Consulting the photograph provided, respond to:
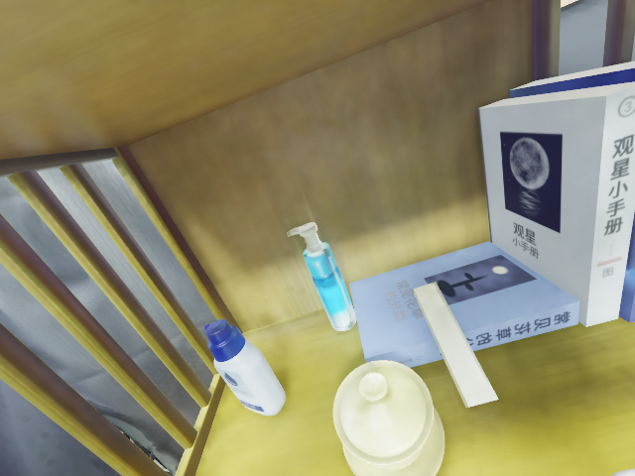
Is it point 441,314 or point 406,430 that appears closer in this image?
point 406,430

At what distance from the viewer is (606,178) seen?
0.223 meters

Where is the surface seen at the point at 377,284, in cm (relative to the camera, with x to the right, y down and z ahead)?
(10.7, 8.0, 44.4)

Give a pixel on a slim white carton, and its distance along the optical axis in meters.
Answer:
(459, 356), 0.278 meters

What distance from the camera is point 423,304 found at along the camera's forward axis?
0.320 m

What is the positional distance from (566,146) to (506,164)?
95 mm

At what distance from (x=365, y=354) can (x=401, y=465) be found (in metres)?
0.119

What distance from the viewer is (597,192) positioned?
229 mm

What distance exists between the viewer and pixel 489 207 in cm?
41.3

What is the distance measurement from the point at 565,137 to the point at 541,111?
1.50 inches

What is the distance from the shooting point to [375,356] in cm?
32.0

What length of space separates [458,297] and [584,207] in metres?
0.169

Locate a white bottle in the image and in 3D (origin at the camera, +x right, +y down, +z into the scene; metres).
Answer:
(263, 393), at (-0.063, 0.188, 0.315)

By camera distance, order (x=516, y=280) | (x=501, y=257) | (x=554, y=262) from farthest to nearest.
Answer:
(x=501, y=257), (x=516, y=280), (x=554, y=262)

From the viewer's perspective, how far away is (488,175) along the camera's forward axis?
386 mm

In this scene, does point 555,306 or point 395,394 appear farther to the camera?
point 555,306

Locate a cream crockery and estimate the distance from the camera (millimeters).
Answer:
(370,416), 224 millimeters

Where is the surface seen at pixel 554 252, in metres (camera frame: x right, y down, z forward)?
(0.290, 0.018, 0.305)

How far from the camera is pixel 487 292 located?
1.129 ft

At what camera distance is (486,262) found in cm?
39.6
